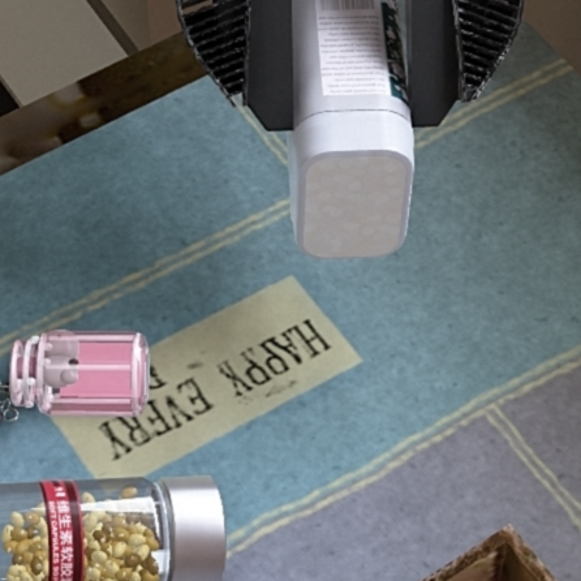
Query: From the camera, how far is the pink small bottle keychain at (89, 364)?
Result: ~0.717 m
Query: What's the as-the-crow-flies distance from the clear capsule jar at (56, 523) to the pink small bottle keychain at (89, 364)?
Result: ~0.084 m
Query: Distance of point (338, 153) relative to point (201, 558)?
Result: ~0.148 m
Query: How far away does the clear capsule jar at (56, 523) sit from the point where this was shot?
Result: ~0.651 m
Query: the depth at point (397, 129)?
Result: ~0.653 m
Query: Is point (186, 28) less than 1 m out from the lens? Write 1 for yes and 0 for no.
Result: 1
